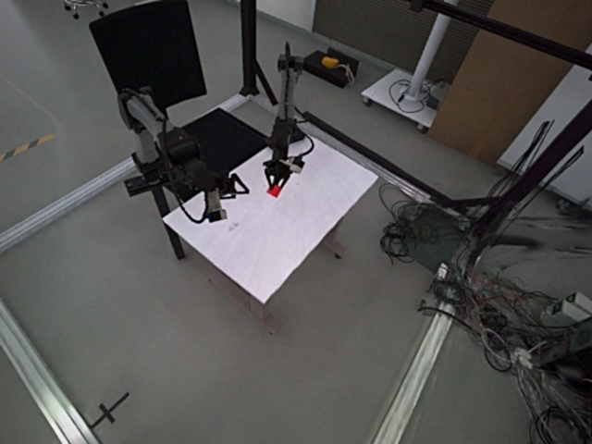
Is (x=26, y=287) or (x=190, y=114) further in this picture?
(x=190, y=114)

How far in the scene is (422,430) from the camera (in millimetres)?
1378

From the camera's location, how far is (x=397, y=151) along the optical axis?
251.2 cm

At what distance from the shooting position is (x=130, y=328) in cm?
151.7

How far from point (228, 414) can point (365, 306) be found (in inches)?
32.52

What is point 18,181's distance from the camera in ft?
6.50

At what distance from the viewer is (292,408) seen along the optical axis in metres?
1.38

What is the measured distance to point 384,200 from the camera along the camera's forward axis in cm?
217.9

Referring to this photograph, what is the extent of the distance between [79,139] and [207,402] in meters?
1.98

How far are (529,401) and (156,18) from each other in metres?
2.41

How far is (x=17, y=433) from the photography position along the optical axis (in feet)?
4.08

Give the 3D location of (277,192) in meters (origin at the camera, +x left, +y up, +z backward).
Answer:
(0.064, 0.103, -1.133)

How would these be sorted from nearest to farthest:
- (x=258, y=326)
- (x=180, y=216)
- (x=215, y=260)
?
(x=215, y=260)
(x=180, y=216)
(x=258, y=326)

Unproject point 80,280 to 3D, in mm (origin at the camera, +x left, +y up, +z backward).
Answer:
(1100, -299, -1635)

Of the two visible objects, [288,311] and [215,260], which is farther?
[288,311]

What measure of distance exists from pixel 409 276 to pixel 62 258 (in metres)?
1.89

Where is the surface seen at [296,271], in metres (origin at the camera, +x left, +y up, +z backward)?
(-0.003, -0.275, -1.786)

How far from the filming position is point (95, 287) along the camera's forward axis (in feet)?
5.32

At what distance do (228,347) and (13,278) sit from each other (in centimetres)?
114.2

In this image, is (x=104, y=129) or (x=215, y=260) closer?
(x=215, y=260)

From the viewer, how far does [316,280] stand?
5.784 feet

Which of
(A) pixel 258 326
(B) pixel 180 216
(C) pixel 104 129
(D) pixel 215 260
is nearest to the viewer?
(D) pixel 215 260

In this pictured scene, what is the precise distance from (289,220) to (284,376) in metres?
0.73
